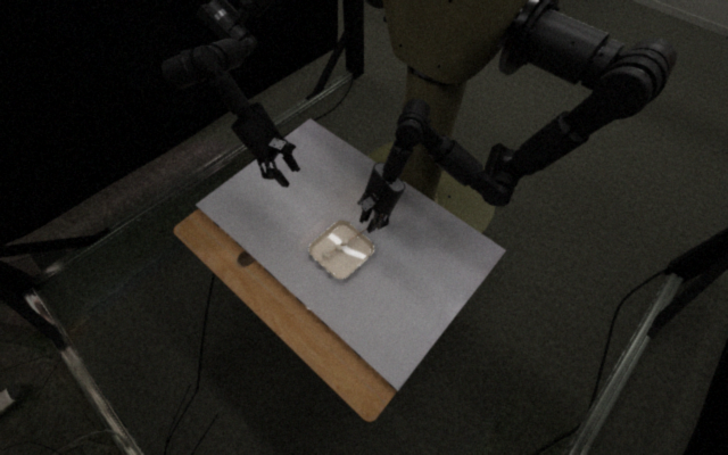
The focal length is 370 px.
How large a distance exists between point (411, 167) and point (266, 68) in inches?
51.51

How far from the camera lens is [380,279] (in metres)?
1.028

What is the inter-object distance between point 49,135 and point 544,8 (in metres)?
1.765

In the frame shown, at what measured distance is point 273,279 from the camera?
1052 millimetres

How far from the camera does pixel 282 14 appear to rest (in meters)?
1.897

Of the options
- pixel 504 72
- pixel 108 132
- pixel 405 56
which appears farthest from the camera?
pixel 108 132

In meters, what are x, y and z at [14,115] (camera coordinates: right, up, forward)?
(-1.266, 0.405, 1.344)

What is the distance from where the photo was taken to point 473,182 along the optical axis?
0.876 metres

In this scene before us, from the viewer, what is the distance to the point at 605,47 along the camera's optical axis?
0.639 meters

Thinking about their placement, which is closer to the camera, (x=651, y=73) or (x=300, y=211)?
(x=651, y=73)

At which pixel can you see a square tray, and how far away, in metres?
[327, 242], 1.081 metres

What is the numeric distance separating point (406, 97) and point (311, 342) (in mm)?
694

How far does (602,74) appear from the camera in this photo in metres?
0.657

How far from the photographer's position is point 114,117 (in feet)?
5.214

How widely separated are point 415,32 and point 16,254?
5.678 feet

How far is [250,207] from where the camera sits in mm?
1147

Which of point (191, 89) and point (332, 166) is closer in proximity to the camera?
point (332, 166)

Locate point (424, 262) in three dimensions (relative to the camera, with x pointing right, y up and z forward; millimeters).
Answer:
(173, -98, 1053)
